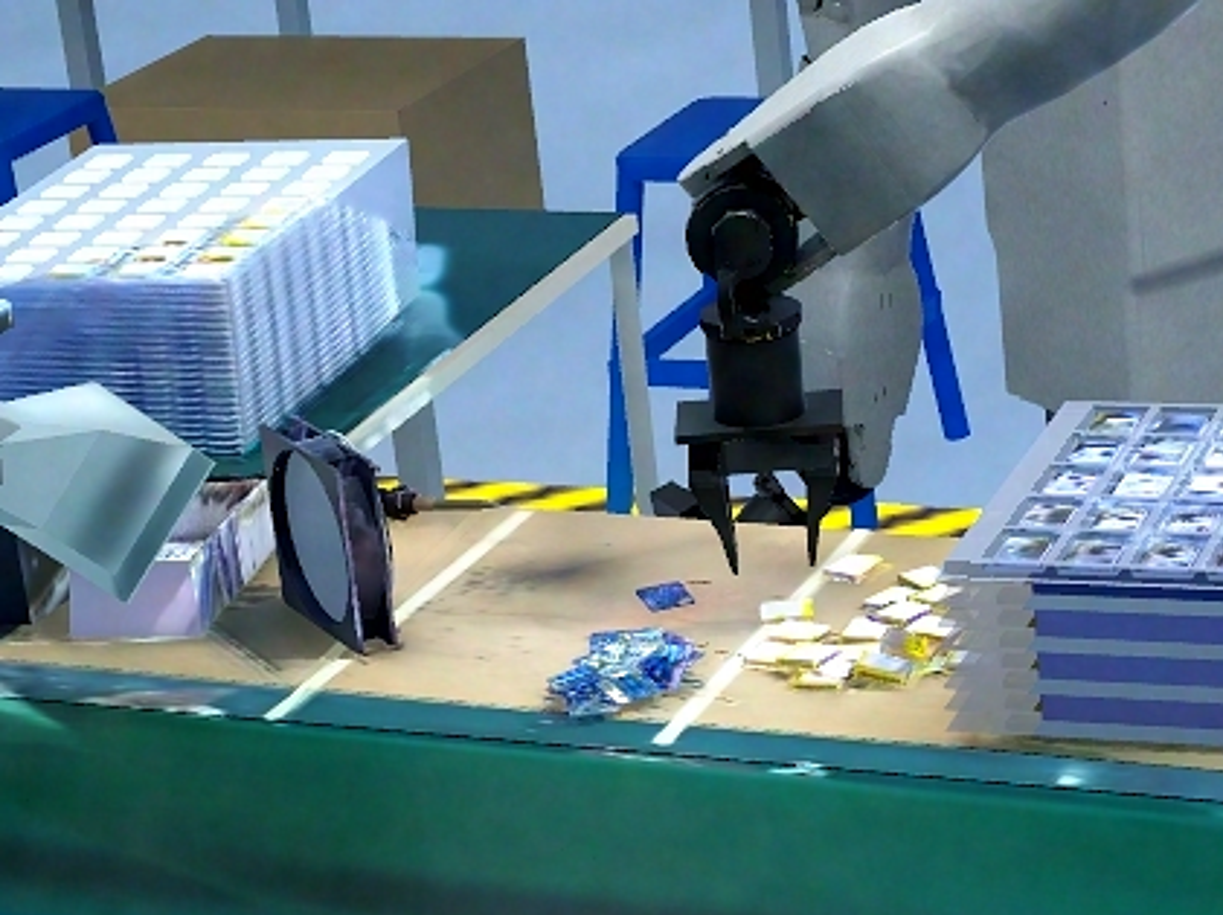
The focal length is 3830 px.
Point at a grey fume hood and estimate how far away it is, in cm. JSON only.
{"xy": [74, 503], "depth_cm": 229.7}
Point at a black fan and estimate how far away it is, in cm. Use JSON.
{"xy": [332, 553], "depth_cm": 240.8}
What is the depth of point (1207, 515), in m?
2.174
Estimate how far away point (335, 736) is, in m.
2.277
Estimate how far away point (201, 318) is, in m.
2.793
